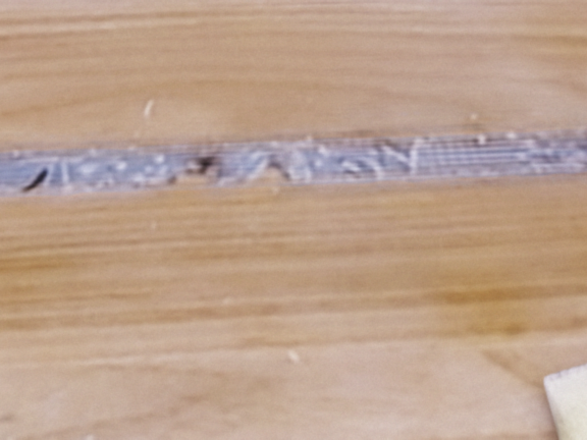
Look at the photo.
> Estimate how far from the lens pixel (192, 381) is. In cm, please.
Approx. 27.2 cm
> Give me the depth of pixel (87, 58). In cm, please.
Approx. 35.8 cm
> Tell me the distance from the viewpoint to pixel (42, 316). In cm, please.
Approx. 28.5 cm
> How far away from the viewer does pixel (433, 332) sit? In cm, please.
Approx. 28.2 cm
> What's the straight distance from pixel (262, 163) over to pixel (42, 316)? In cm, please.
Approx. 9.2 cm
